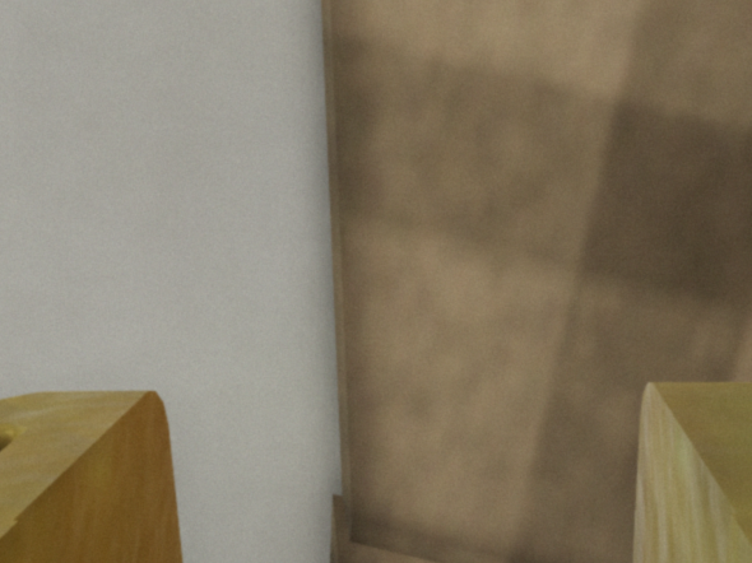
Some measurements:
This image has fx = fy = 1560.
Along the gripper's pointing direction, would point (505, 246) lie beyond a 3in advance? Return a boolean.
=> false
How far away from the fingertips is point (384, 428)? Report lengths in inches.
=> Approximately 2.3in.
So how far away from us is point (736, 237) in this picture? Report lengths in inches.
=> 4.9in, roughly.
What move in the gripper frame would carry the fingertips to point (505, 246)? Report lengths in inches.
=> Move 0.2in to the right, 0.6in down and 2.0in forward.
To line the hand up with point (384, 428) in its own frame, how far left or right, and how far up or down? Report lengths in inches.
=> It's 0.2in to the left and 1.2in down.
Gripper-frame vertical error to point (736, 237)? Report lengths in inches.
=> The gripper should go 0.5in down.
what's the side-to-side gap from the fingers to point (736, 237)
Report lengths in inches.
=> Around 1.0in to the right.
